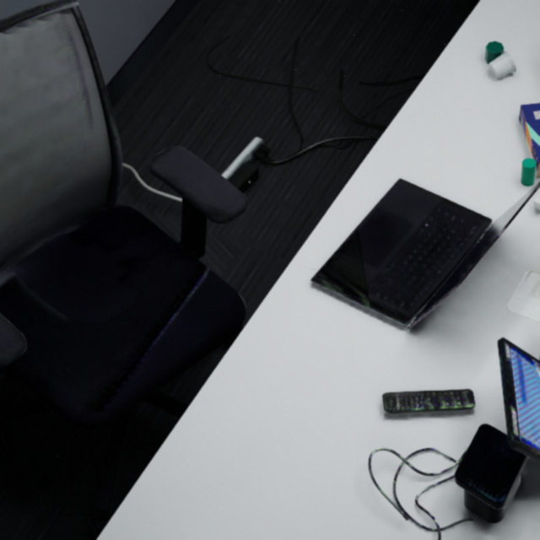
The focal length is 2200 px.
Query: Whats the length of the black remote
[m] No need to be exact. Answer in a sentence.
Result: The maximum extent of the black remote is roughly 0.2 m.
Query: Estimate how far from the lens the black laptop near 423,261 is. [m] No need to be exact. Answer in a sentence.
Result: The black laptop near 423,261 has a depth from the camera of 4.5 m.
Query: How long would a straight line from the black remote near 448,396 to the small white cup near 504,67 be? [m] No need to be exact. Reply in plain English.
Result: Straight-line distance, the black remote near 448,396 to the small white cup near 504,67: 0.9 m.
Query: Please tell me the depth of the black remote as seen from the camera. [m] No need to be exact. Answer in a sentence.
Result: The black remote appears at a camera distance of 4.3 m.
